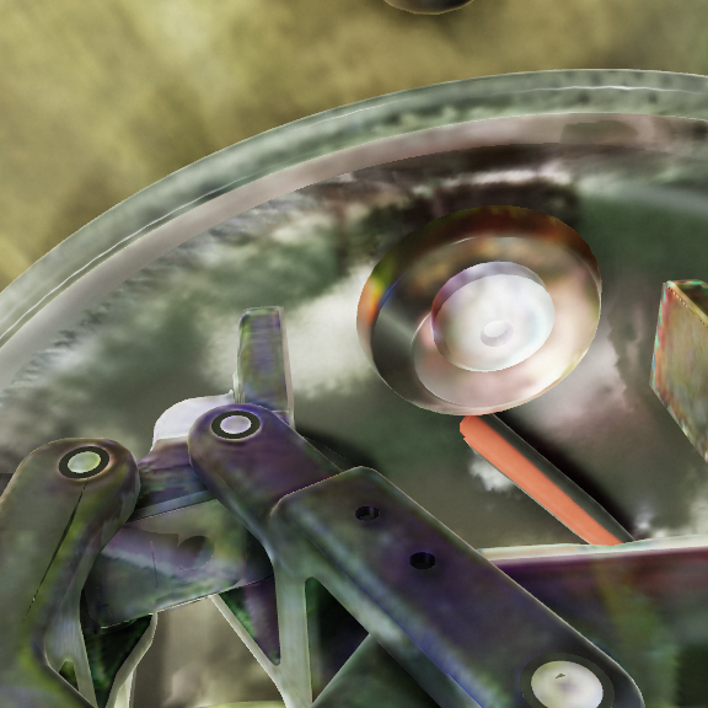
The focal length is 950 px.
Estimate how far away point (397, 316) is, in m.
0.174
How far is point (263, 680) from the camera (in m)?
0.203
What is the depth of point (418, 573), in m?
0.085
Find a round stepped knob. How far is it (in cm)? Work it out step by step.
Location: (456, 309)
Edges: (356, 310), (599, 310)
Apparent span = 599 − 356 = 243 px
True span ≈ 4.6 cm
Distance = focal length × true span / apparent span = 950 × 4.6 / 243 = 18.0 cm
